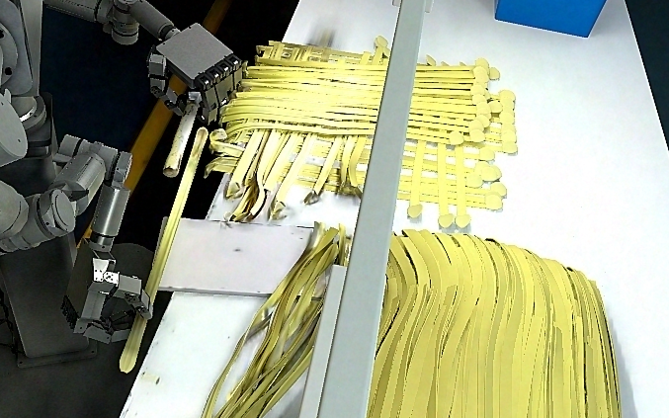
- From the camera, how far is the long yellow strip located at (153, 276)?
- 4.8 feet
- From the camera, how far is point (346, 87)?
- 6.8 feet
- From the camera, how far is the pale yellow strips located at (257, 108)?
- 6.5 feet
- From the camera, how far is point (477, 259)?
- 4.7 feet
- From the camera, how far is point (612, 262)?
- 5.7 feet
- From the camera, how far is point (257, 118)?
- 6.4 feet
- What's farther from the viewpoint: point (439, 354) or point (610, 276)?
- point (610, 276)
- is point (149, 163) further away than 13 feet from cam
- no
